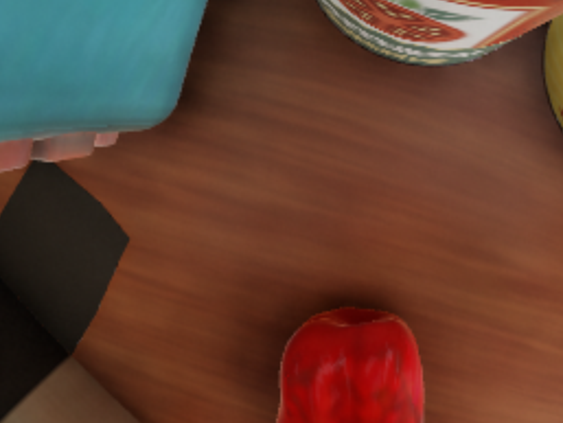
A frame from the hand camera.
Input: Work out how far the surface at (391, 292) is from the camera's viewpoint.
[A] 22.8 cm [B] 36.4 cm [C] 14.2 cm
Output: [C]
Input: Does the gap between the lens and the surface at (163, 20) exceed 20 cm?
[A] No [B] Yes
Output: [A]
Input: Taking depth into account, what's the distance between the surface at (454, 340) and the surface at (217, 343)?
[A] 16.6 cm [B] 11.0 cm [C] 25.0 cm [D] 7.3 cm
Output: [D]
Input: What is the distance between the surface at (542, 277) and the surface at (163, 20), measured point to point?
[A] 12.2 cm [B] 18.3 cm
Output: [A]
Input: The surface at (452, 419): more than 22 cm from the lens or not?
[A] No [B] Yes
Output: [A]
